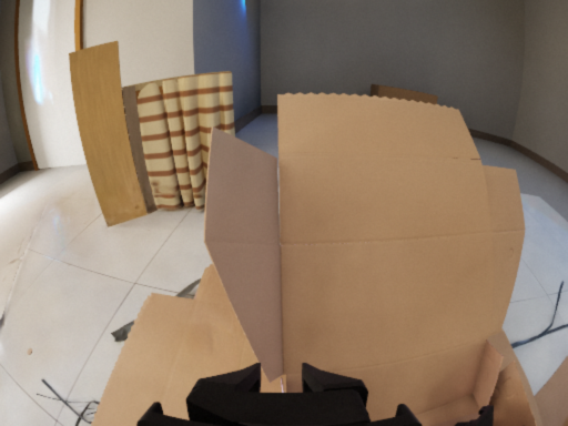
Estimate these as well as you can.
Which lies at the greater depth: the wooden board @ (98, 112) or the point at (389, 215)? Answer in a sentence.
The wooden board @ (98, 112) is farther.
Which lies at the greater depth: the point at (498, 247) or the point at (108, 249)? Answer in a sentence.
The point at (108, 249) is farther.
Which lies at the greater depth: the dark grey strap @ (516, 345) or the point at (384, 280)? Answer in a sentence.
The dark grey strap @ (516, 345) is farther.
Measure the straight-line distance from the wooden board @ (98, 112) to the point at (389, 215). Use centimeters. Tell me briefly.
Estimated: 82.9 centimeters.
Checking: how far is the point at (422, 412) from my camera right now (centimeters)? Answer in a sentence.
The camera is 22.5 centimeters from the point at (422, 412).
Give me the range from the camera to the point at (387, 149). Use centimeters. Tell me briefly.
28.7 centimeters from the camera.
